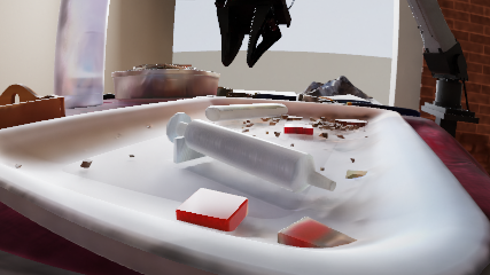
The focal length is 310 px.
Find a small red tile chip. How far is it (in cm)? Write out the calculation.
Pixel: (217, 204)
Opposite edges: (182, 202), (245, 216)
Size in pixels = √((245 − 182)² + (216 − 202)²) = 65 px
Physical size ≈ 1.7 cm
Depth = focal length × physical size ÷ size in pixels = 310 × 1.7 ÷ 65 = 8.1 cm
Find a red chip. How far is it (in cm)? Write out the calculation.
Pixel: (294, 236)
Opposite edges: (282, 230), (349, 236)
Size in pixels = √((349 − 282)² + (236 − 230)²) = 67 px
Physical size ≈ 1.4 cm
Depth = focal length × physical size ÷ size in pixels = 310 × 1.4 ÷ 67 = 6.5 cm
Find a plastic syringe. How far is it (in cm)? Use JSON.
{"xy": [285, 163], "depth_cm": 9.7}
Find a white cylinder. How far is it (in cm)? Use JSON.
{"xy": [251, 109], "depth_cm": 25.7}
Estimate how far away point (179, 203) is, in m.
0.091
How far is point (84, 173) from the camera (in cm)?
10.9
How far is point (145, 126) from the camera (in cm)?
19.6
